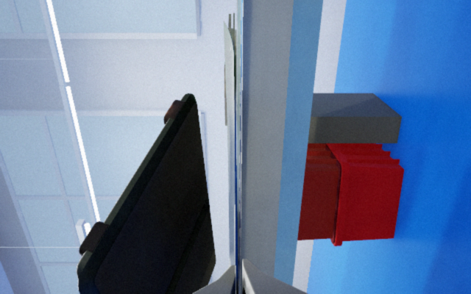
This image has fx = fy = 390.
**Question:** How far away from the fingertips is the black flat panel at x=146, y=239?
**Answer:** 14.2 cm

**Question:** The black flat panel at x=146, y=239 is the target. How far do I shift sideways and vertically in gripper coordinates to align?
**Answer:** 7.4 cm to the left; 4.2 cm down

